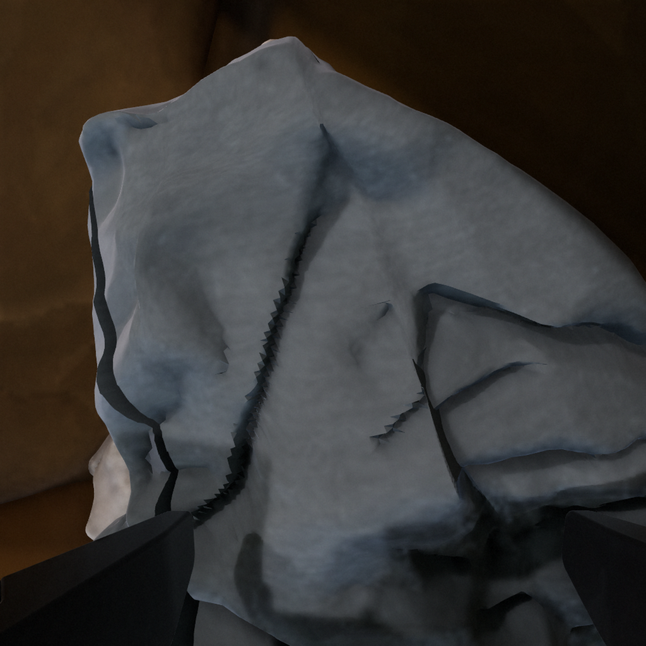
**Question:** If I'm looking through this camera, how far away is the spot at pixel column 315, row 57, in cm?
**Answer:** approx. 13 cm

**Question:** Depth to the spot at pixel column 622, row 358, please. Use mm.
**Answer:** approx. 114 mm

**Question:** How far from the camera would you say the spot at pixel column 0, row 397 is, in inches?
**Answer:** approx. 14 in

